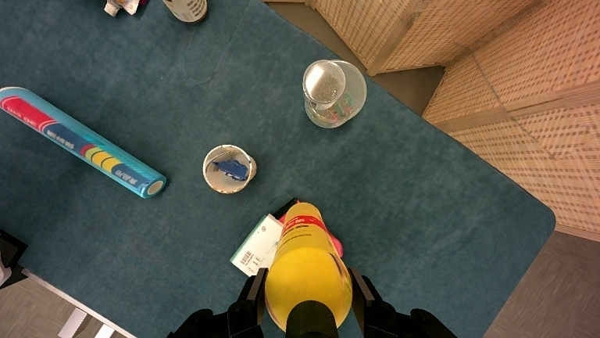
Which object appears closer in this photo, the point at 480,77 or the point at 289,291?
the point at 289,291

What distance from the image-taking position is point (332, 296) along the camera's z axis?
108 mm

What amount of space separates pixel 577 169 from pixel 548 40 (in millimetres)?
441

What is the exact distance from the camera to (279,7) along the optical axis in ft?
3.550

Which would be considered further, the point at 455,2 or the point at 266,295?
the point at 455,2

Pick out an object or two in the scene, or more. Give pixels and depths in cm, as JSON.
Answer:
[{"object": "yellow bottle", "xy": [298, 269], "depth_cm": 11.5}, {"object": "blue snack packet", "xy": [234, 167], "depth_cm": 29.1}, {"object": "light blue tube", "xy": [126, 171], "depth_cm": 31.0}, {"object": "clear plastic jar", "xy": [314, 118], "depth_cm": 33.4}]

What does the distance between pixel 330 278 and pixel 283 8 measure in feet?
4.690

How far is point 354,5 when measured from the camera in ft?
2.801

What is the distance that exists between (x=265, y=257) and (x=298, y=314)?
10.55 inches

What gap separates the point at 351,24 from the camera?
94.4cm

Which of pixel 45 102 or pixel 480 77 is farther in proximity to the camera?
pixel 480 77

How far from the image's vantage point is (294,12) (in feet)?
3.563

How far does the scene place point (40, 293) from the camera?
3.530 ft

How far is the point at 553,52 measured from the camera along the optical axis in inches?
22.50

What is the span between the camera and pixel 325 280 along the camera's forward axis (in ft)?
0.367

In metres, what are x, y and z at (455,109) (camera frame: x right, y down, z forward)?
(0.757, -0.290, 0.864)

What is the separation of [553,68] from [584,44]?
0.067 m

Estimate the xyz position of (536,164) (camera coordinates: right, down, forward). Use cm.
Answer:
(83.8, -1.5, 63.0)
